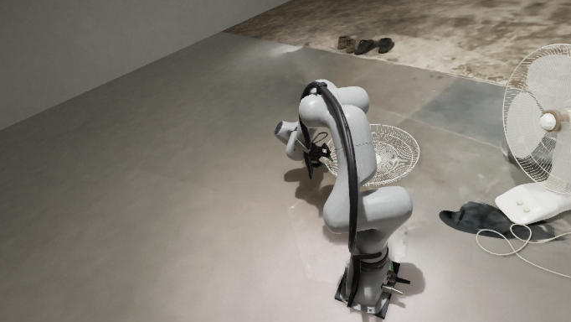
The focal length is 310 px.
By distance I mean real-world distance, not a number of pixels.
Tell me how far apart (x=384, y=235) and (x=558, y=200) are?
2.374 feet

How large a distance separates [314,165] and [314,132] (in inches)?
15.79

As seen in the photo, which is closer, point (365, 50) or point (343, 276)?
point (343, 276)

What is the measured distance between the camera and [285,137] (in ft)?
4.437

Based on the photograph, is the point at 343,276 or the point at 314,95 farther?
the point at 343,276

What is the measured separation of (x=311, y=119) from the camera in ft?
2.953

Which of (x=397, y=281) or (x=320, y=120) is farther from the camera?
(x=397, y=281)

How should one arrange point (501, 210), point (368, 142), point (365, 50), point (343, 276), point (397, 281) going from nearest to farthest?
point (368, 142), point (397, 281), point (343, 276), point (501, 210), point (365, 50)

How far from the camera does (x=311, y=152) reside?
1.439 meters

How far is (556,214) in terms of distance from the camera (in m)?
1.099

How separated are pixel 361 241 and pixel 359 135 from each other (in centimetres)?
33.6

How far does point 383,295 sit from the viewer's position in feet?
3.350

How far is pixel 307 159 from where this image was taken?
1243mm

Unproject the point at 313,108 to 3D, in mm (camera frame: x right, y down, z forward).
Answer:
(84, -152, 889)

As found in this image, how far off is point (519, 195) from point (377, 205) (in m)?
0.713

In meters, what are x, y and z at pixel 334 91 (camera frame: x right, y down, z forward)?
(0.149, -0.207, 0.918)

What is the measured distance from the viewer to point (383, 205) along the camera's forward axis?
844 millimetres

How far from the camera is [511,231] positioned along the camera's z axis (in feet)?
3.606

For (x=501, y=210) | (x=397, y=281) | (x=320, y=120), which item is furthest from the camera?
(x=501, y=210)

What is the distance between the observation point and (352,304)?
3.347 ft

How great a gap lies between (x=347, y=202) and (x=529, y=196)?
2.614ft

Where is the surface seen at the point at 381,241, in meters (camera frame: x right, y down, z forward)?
(0.288, 0.240, 0.912)

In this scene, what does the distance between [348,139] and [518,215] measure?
84.2 cm
